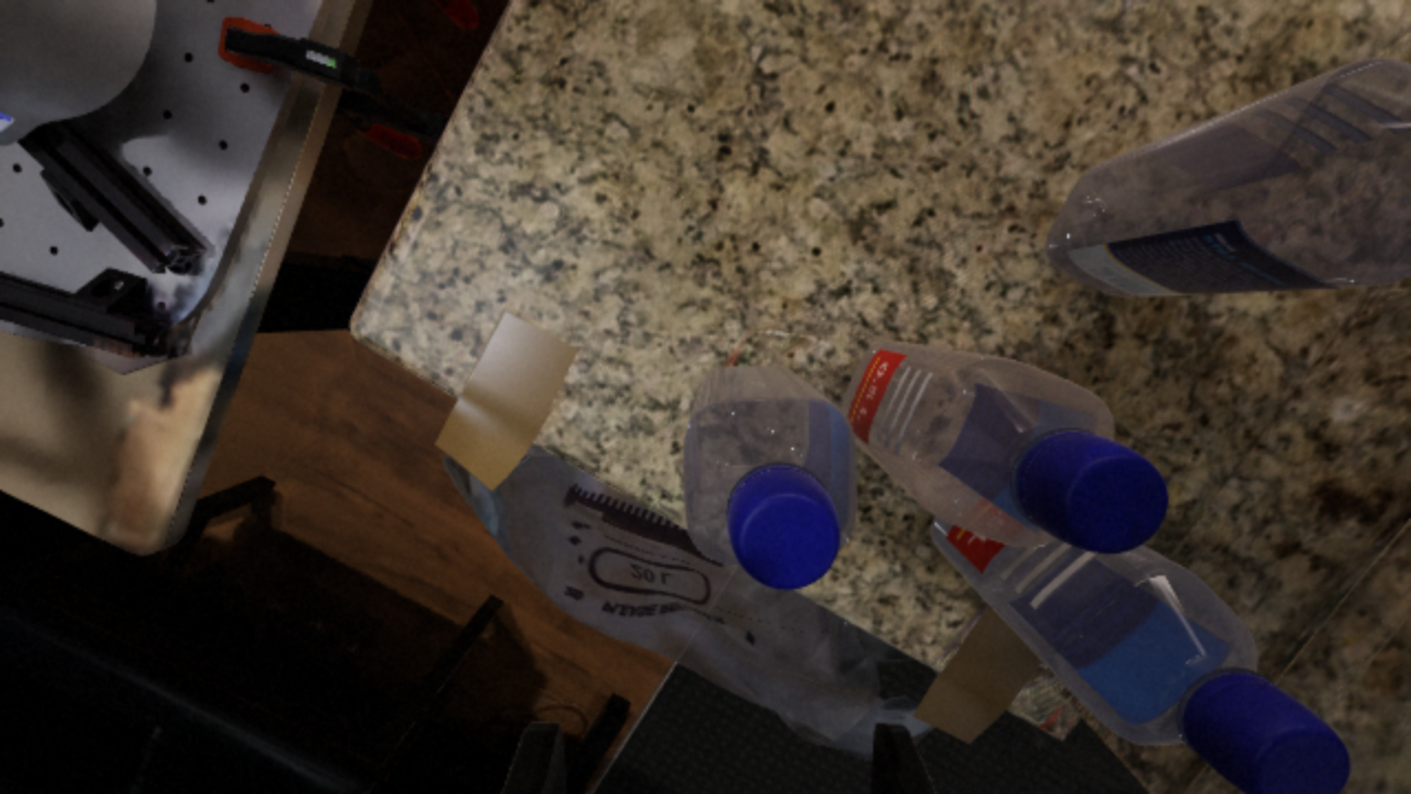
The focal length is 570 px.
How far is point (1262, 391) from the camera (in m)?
0.318
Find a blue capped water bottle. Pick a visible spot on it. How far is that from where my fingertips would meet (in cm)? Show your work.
Where the fingertips would meet: at (716, 738), depth: about 13.3 cm
Blue capped water bottle: at (733, 431), depth: about 18.6 cm
Ahead = object depth - fingertip depth = 18.6 - 13.3 = 5.3 cm
Right of the fingertips: about 0.7 cm
Down from the fingertips: about -6.9 cm
Straight-line distance = sqrt(ahead^2 + right^2 + down^2) = sqrt(5.3^2 + 0.7^2 + (-6.9)^2) = 8.7 cm
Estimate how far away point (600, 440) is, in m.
0.331
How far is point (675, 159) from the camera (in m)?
0.307
